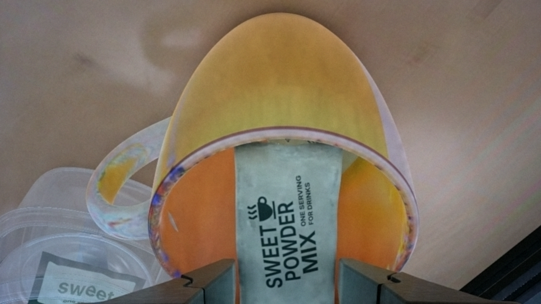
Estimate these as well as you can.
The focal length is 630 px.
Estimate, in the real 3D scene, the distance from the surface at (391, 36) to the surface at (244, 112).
11.4 cm
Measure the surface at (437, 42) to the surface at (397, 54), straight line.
1.8 cm
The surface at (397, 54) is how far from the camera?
27.8 cm
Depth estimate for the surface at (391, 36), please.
27.2 cm
